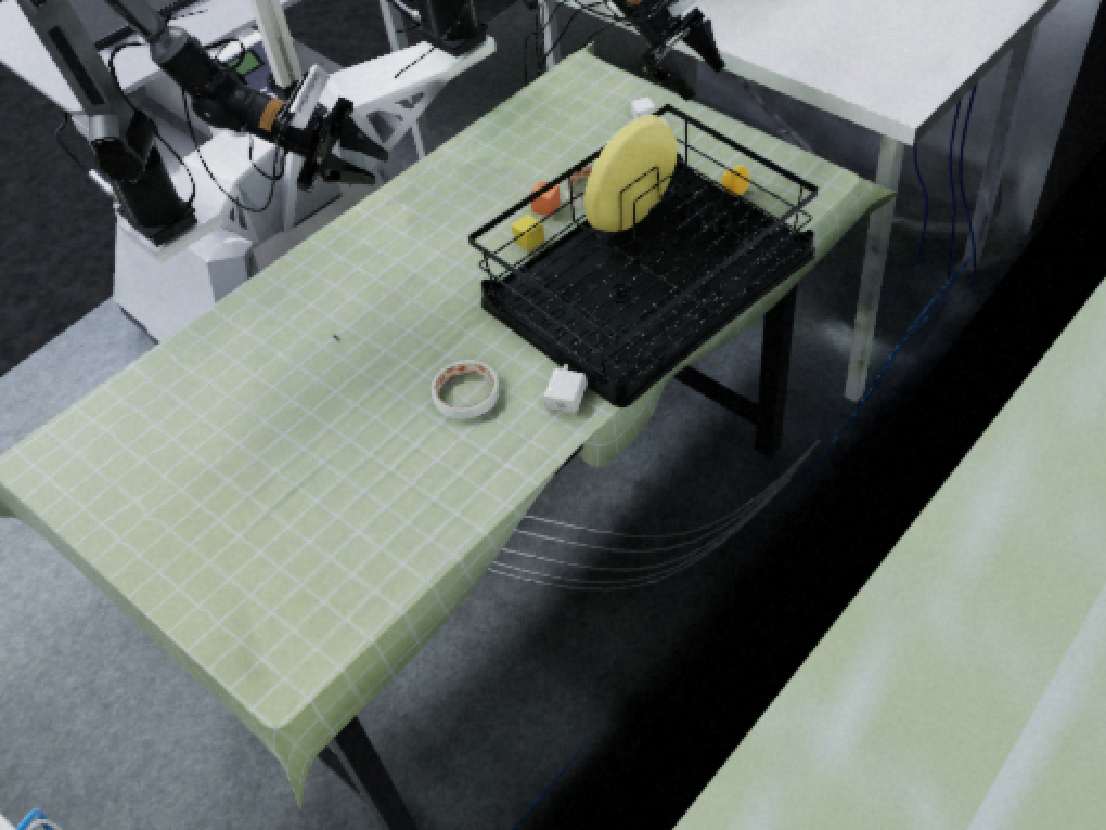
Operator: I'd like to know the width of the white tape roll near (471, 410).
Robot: about 0.09 m
